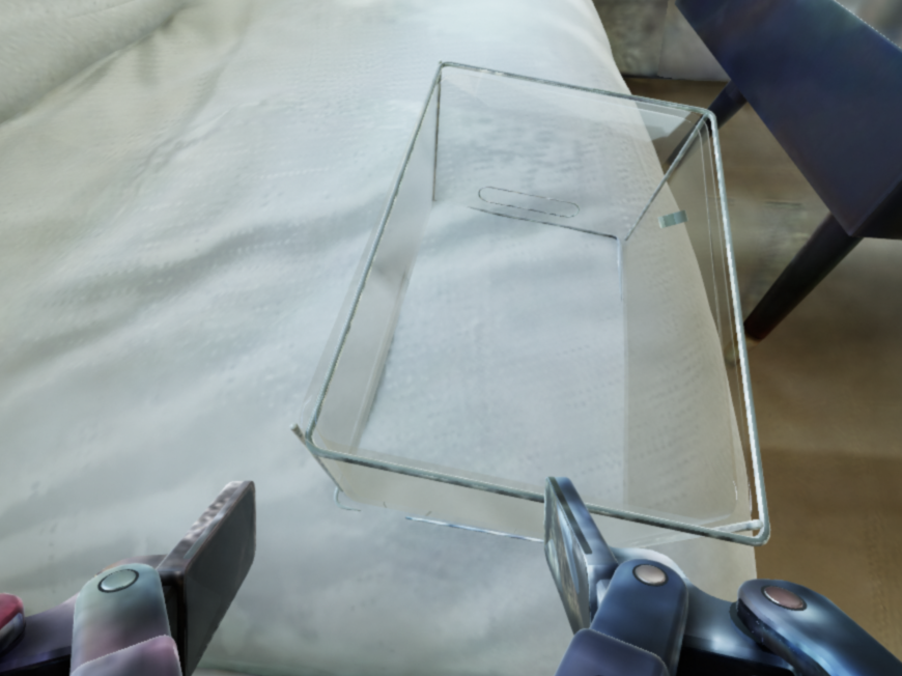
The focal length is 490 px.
The vertical component of the clear box at x=429, y=395's offset from the gripper axis, in the wrist image, is 0.025 m up.
Depth aside, aligning with pixel x=764, y=530 needs a move of 0.105 m right and 0.012 m down.
Laterally, the clear box at x=429, y=395 lies away from the gripper tips by 0.007 m right.
To line the gripper up with pixel x=760, y=465 in its own frame, it must move 0.003 m up.
Ignoring sideways offset, pixel x=760, y=465 is ahead of the fingertips along the gripper's pointing direction by 0.016 m.
